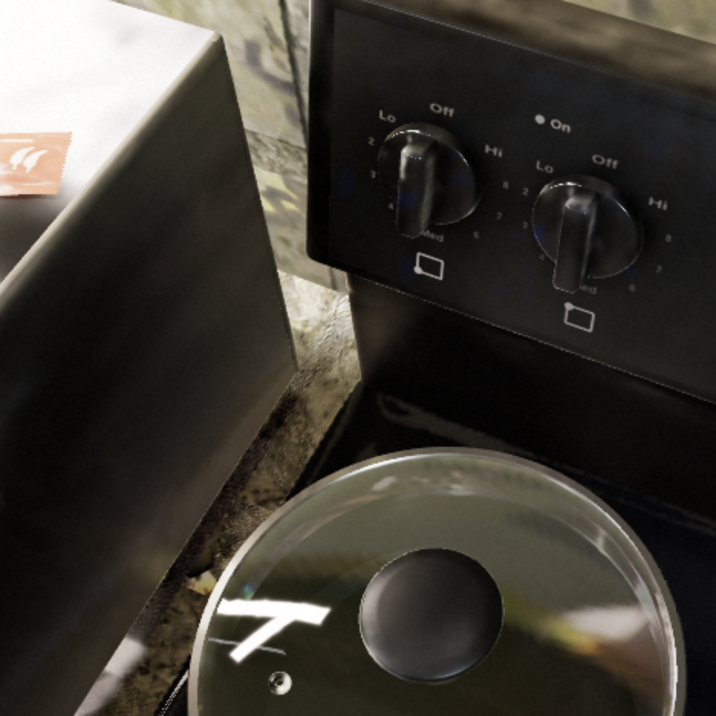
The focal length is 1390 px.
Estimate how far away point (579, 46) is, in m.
0.543
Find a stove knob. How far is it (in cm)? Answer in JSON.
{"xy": [571, 211], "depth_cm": 55.1}
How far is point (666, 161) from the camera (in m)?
0.548
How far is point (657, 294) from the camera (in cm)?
58.4
